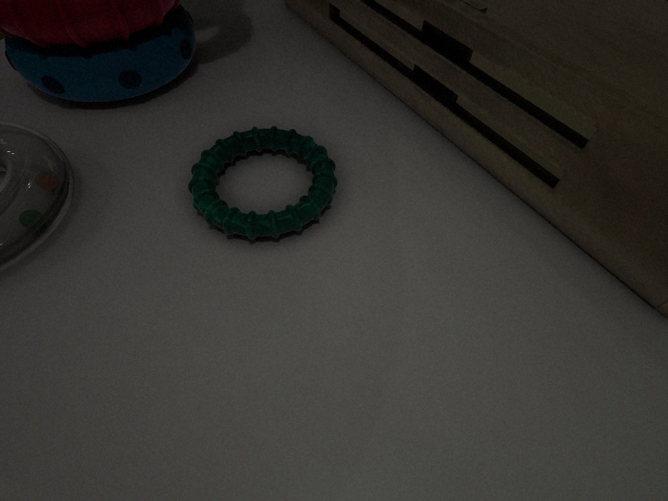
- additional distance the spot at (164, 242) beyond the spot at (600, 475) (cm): 4.2
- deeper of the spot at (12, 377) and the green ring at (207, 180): green ring at (207, 180)
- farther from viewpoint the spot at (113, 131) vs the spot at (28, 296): spot at (113, 131)
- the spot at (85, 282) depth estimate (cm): 13.5
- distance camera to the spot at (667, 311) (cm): 13.1
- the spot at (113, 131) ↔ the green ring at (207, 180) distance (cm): 7.5
